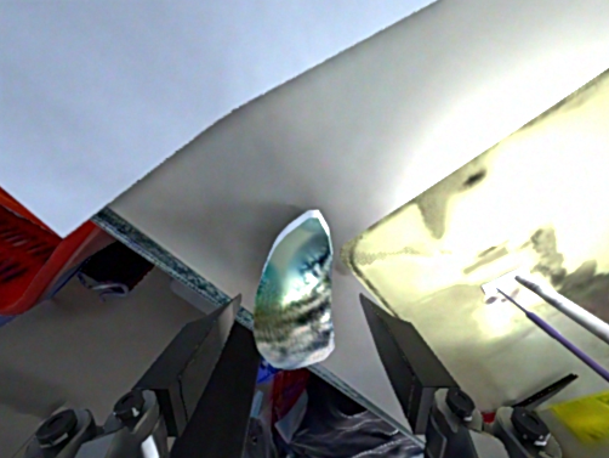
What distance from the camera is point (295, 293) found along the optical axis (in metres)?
0.107

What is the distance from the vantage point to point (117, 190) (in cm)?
10.7

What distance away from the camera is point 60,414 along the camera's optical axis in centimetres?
4.5

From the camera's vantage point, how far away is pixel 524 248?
0.127 m

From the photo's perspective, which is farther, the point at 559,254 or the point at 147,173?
the point at 559,254

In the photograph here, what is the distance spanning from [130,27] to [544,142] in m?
0.200

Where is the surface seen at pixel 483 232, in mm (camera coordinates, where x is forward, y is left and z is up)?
(122, -115, -3)

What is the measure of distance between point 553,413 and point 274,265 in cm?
38.5

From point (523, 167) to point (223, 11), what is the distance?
16.3 cm

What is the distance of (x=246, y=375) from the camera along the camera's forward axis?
0.427 metres

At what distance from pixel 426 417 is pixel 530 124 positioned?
5.45 inches

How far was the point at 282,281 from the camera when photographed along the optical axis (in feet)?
0.332

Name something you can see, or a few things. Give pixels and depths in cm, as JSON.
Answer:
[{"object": "mottled rag", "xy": [299, 256], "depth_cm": 10.5}]

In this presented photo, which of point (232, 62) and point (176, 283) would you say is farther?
point (176, 283)

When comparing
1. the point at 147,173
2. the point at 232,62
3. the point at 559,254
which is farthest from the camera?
the point at 559,254

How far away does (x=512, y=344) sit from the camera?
0.172 m

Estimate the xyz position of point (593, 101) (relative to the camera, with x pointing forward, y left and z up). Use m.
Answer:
(0.091, -0.139, 0.061)

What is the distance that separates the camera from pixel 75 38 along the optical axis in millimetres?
79
